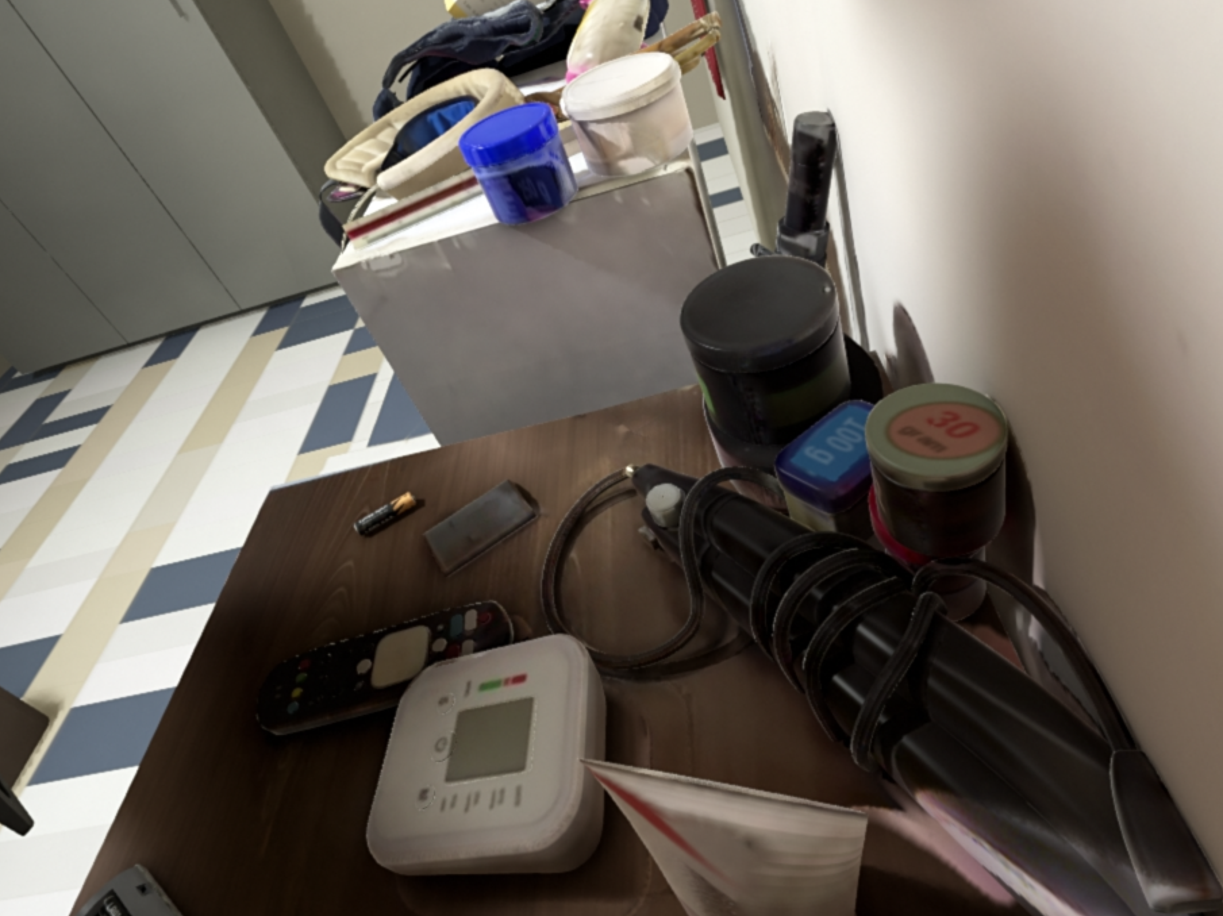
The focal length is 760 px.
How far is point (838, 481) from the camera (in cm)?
35.2
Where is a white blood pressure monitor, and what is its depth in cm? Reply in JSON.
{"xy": [542, 812], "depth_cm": 30.9}
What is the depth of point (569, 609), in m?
0.435
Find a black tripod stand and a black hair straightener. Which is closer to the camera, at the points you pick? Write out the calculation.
Black tripod stand: at (807, 137), depth ≈ 49.3 cm
Black hair straightener: at (810, 596), depth ≈ 34.1 cm
Compare the depths: 34.1 < 49.3
Answer: black hair straightener
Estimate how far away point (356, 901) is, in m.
0.348
